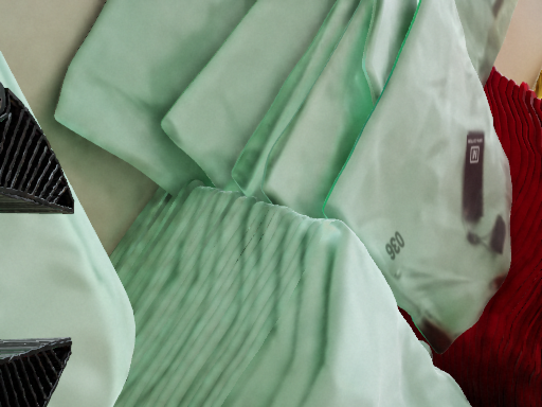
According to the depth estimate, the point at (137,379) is 44.9 centimetres from the camera.
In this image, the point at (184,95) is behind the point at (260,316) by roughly 7.0 centimetres.
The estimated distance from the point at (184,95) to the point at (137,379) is 21.7 centimetres.
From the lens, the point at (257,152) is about 53.9 centimetres away.
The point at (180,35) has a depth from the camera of 52.1 centimetres.
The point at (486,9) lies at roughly 85.6 centimetres from the camera.
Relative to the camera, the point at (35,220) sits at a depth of 29.8 centimetres.
